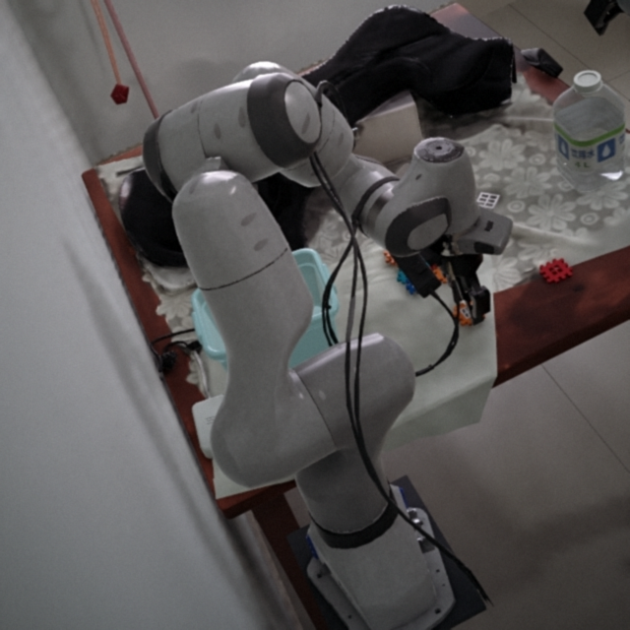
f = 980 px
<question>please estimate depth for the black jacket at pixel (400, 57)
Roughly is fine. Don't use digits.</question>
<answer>one hundred ninety-one centimetres</answer>
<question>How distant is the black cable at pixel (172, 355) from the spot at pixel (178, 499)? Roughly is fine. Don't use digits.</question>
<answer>sixty-five centimetres</answer>
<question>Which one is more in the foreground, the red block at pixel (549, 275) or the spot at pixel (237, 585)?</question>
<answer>the spot at pixel (237, 585)</answer>
